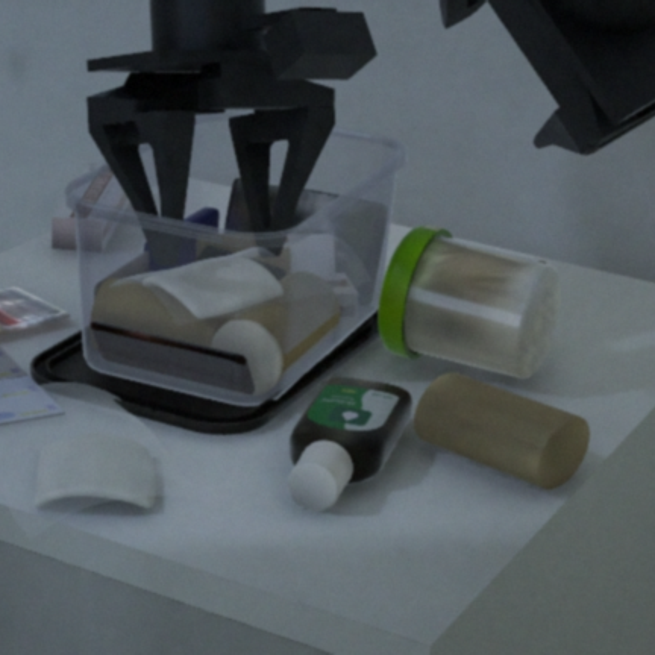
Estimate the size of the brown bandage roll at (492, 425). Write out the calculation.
Physical span ≈ 8.0 cm
Edges: (421, 397), (581, 460)
Span in pixels = √((581 - 421)² + (460 - 397)²) = 172 px
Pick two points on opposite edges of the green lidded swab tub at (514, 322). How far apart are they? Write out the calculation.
Physical span ≈ 6.1 cm
Edges: (468, 365), (497, 250)
Span in pixels = √((497 - 468)² + (365 - 250)²) = 119 px
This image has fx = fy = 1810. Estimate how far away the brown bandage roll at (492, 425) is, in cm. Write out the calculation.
Depth = focal length × physical span / span in pixels = 1810 × 8.0 / 172 = 84.2 cm
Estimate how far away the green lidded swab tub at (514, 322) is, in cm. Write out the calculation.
Depth = focal length × physical span / span in pixels = 1810 × 6.1 / 119 = 92.8 cm
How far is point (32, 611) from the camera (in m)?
0.79
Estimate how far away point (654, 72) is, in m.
0.63
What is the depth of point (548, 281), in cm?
91.6
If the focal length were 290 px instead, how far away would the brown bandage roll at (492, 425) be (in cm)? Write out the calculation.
Depth = focal length × physical span / span in pixels = 290 × 8.0 / 172 = 13.5 cm
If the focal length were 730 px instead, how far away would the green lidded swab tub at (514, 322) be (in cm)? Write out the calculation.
Depth = focal length × physical span / span in pixels = 730 × 6.1 / 119 = 37.4 cm
